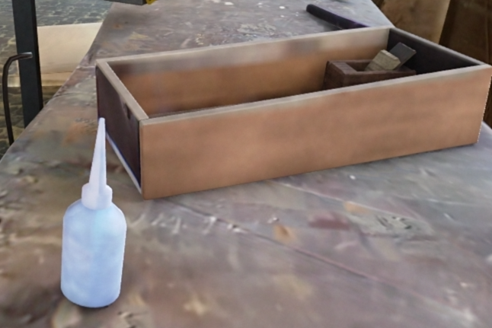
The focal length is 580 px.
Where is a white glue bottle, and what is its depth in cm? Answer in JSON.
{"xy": [83, 227], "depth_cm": 30.9}
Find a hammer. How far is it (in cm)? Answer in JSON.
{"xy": [354, 23], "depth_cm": 84.1}
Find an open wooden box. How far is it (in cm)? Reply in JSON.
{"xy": [189, 103], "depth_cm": 57.1}
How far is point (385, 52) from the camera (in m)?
0.607
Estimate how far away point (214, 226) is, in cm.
41.6
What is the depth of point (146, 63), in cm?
53.4
